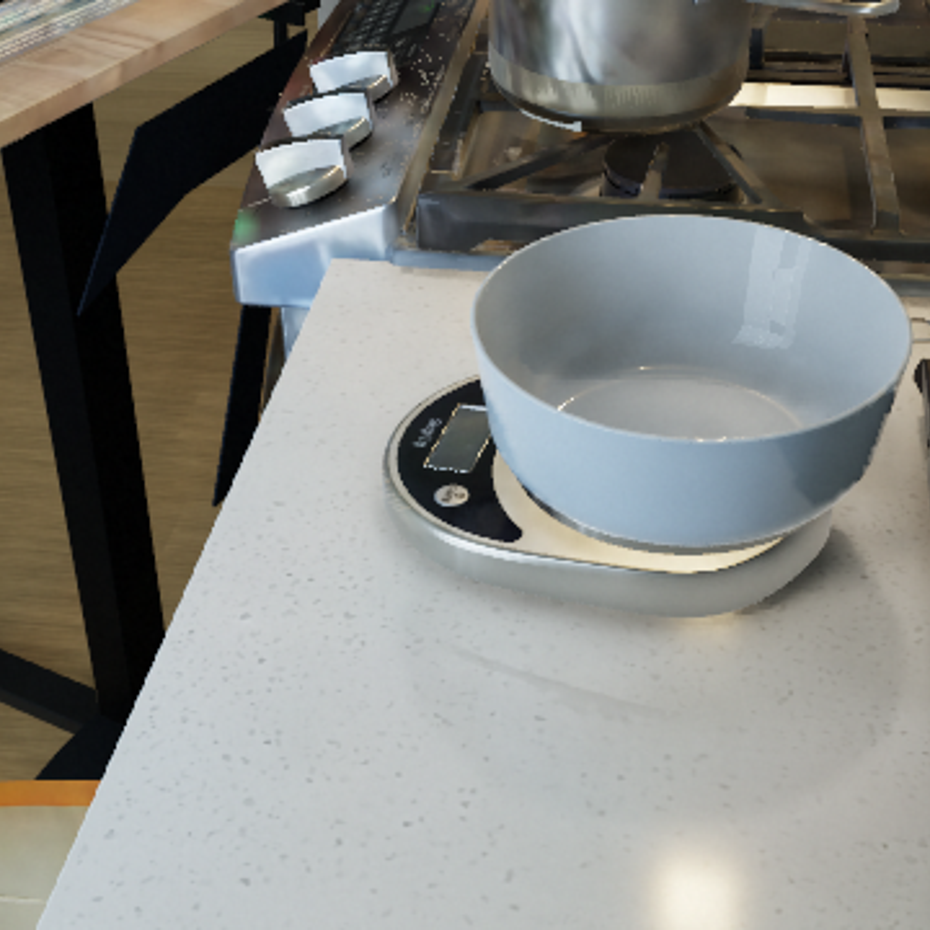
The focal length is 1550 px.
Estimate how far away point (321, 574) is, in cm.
66.4
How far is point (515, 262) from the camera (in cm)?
66.6
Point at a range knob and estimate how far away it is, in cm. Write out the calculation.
Position in the image: (319, 187)
Edges: (266, 183), (351, 148)
Size in the image = √((351 - 266)² + (183 - 148)²) = 92 px
Real size ≈ 5.6 cm
Distance = focal length × real size / size in the image = 1550 × 5.6 / 92 = 94.3 cm
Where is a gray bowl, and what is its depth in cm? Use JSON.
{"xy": [724, 409], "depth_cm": 68.6}
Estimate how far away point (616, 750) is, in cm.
58.1
